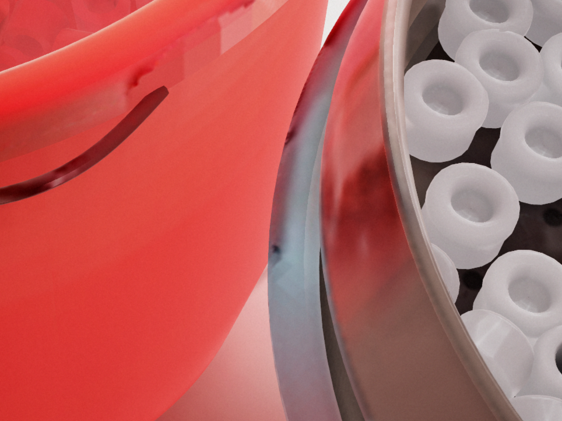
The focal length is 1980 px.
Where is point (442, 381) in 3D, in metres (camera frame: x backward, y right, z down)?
(-0.420, 0.034, 0.036)

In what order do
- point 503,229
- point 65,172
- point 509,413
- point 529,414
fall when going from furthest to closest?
point 65,172
point 503,229
point 529,414
point 509,413

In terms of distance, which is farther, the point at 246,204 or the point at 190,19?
the point at 246,204

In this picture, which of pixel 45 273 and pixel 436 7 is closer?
pixel 436 7

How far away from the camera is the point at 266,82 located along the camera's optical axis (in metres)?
0.654

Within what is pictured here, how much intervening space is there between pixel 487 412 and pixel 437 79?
0.444 feet

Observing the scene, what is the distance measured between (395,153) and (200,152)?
223 mm

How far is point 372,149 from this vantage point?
1.473 feet

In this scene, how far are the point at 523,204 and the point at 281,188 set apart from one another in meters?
0.065

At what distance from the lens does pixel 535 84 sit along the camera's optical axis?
0.524 meters

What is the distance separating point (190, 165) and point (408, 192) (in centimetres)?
23.0

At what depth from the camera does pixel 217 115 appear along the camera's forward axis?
631mm

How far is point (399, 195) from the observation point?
16.56 inches

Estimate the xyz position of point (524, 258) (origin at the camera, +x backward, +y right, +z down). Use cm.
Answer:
(-49.0, 6.0, 1.2)

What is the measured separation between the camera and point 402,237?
429 millimetres

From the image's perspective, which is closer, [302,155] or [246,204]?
[302,155]

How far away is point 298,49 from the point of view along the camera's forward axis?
0.673 metres

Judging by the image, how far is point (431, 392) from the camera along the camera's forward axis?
42.5 centimetres

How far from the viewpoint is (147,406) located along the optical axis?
2.642 feet

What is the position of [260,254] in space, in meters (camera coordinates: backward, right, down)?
(-0.778, -0.008, 0.017)

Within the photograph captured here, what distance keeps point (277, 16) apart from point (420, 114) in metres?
0.126

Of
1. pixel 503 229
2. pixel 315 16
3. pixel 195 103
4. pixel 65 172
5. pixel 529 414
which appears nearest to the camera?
pixel 529 414

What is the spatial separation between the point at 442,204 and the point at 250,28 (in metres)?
0.094
